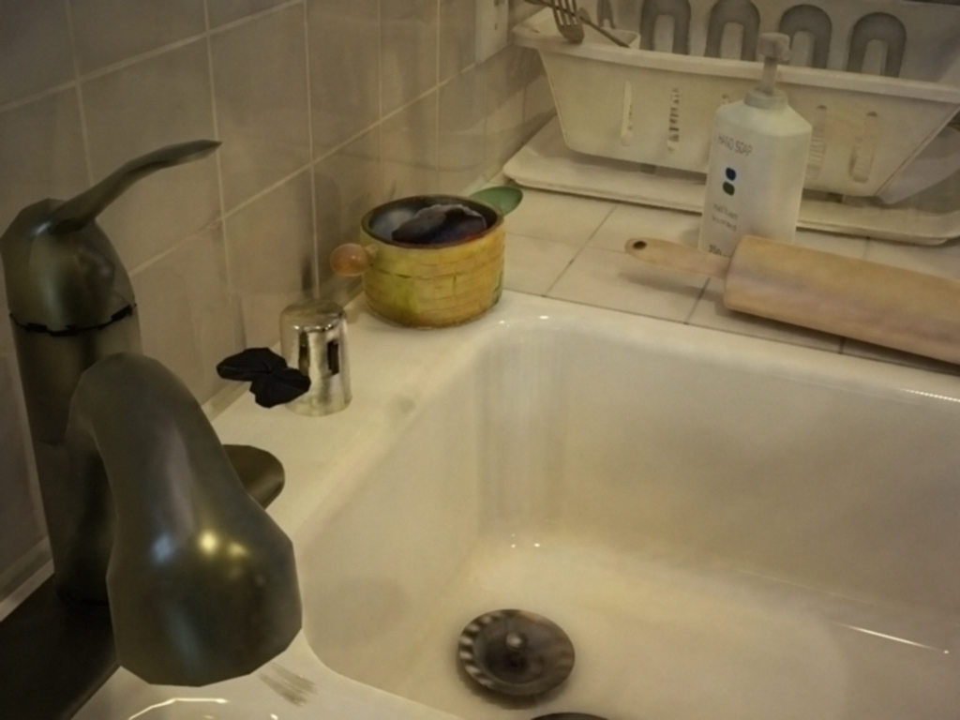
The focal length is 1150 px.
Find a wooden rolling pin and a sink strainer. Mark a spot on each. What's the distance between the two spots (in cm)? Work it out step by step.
Wooden rolling pin: at (790, 275), depth ≈ 82.7 cm
Sink strainer: at (520, 648), depth ≈ 79.7 cm
Offset across the image ≈ 32.4 cm
Depth offset = 82.7 − 79.7 = 3.0 cm
Straight-line distance = √(offset across the image² + depth offset²) = √(32.4² + 3.0²) = 32.5 cm
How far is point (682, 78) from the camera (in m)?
1.044
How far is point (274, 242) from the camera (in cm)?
75.9
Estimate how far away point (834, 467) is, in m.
0.819
